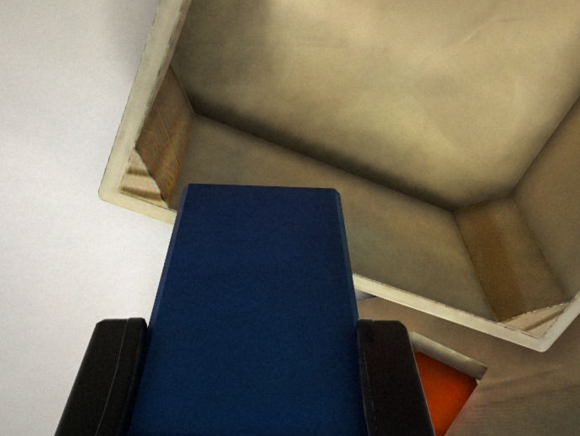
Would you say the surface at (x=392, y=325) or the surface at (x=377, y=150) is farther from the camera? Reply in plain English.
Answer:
the surface at (x=377, y=150)
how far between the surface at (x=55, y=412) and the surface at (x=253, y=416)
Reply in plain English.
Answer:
I'd say 24.4 centimetres.
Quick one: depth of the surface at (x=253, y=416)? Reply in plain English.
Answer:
Roughly 7.5 centimetres.
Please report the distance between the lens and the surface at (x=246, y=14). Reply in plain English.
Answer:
I'd estimate 19.1 centimetres.
